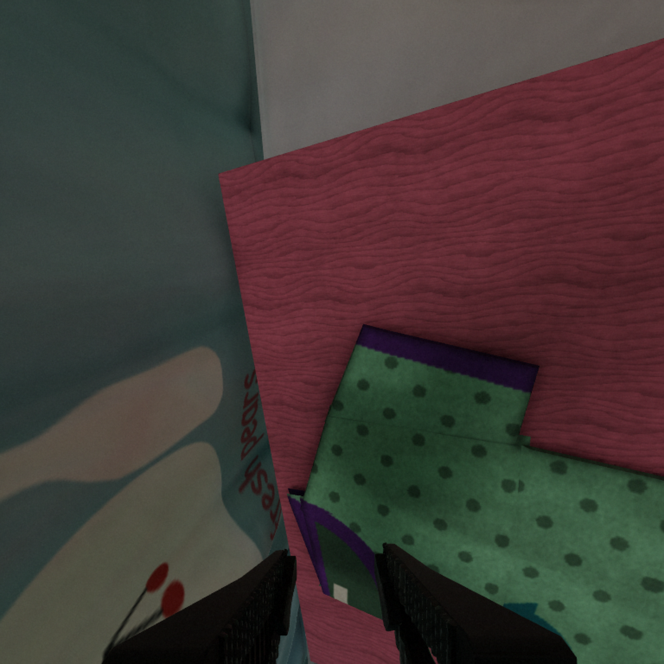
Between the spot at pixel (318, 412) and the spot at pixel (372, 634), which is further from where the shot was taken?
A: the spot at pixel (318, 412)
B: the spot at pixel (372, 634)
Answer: B
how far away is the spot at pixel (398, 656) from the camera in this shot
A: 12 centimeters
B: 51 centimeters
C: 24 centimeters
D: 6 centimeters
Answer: C
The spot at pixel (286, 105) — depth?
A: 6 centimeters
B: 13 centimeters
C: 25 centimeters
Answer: C
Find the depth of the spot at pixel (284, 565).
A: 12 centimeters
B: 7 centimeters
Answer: A
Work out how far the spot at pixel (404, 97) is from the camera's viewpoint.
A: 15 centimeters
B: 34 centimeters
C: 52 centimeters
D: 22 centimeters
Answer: D
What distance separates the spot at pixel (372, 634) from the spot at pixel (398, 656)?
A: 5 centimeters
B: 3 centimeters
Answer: B
